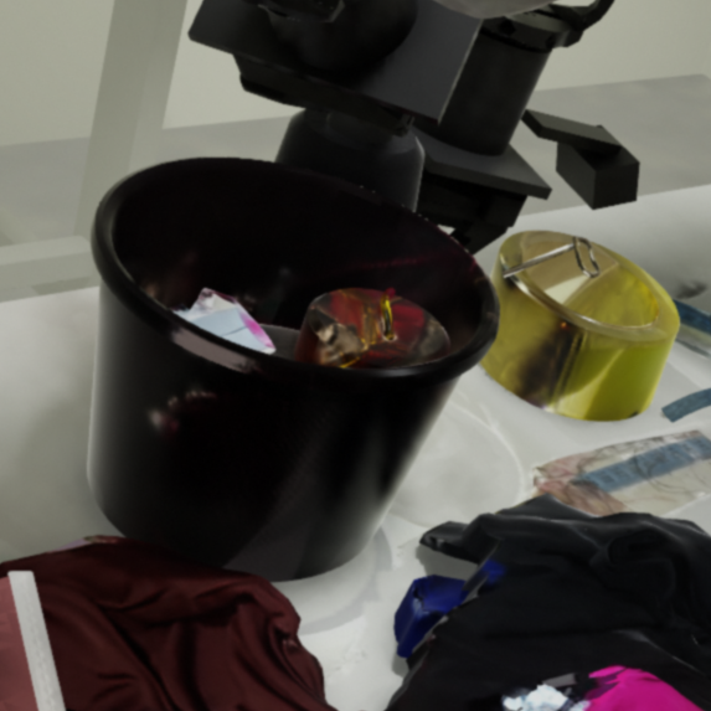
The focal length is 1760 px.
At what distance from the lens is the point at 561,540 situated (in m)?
0.646

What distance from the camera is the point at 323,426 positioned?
61.8 centimetres

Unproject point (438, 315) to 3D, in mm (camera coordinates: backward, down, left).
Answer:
(-711, -16, -34)

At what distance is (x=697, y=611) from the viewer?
62.3cm

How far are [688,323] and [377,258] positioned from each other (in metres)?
0.268

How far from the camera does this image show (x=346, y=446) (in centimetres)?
62.9

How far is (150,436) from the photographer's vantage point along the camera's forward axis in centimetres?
63.6

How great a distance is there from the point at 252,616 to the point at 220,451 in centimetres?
5.9

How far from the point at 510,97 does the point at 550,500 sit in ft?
0.633

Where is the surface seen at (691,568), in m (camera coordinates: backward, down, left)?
(-0.629, 0.076, -0.119)

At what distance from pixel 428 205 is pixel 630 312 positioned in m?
0.132

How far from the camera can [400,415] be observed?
2.076 ft

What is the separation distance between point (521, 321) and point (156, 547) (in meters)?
0.264

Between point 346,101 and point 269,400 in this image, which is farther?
point 346,101

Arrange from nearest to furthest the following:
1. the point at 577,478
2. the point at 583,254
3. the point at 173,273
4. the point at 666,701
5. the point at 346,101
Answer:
the point at 666,701, the point at 346,101, the point at 173,273, the point at 577,478, the point at 583,254

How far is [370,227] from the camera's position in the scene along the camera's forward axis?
2.393 feet

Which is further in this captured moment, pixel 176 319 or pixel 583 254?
pixel 583 254

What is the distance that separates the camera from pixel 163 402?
2.046ft

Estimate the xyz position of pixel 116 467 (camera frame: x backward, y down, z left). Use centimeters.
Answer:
(-65.9, 4.2, 9.0)

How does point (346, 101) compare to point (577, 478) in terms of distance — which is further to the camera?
point (577, 478)

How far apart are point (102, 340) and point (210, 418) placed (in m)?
0.060

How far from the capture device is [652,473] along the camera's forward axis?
2.643ft

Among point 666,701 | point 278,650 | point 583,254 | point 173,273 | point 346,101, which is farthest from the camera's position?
point 583,254
